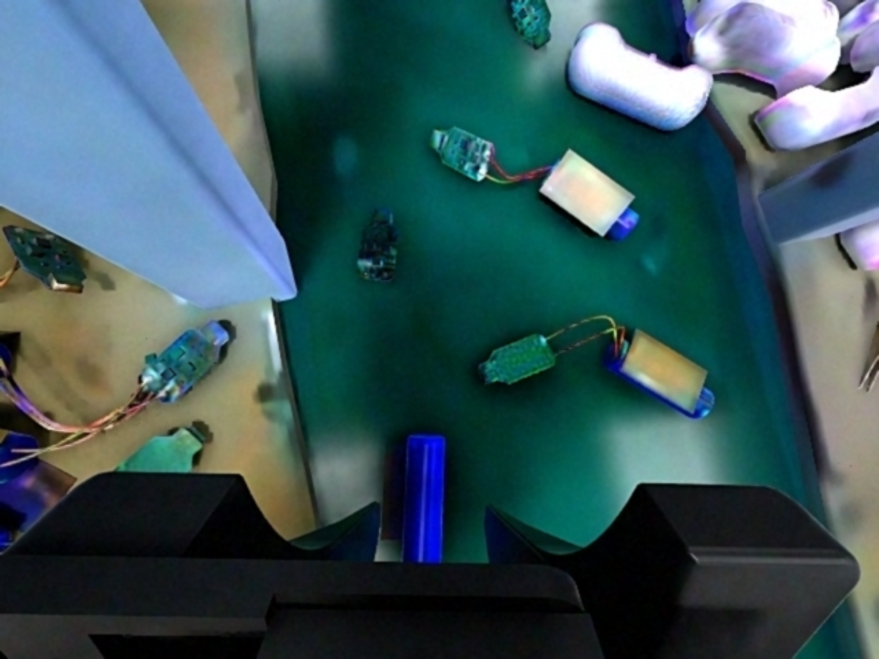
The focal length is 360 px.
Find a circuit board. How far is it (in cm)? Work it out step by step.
Position in the image: (386, 239)
Opposite edges: (374, 279), (383, 208)
Apparent size = √((383 − 374)² + (279 − 208)²) = 72 px
Physical size ≈ 4.1 cm
Distance = focal length × physical size / apparent size = 360 × 4.1 / 72 = 20.5 cm
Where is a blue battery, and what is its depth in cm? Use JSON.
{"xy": [409, 508], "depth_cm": 17.0}
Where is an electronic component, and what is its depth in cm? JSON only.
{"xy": [588, 202], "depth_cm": 20.9}
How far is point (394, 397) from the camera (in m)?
0.194
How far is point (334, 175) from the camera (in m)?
0.210
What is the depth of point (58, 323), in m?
0.167
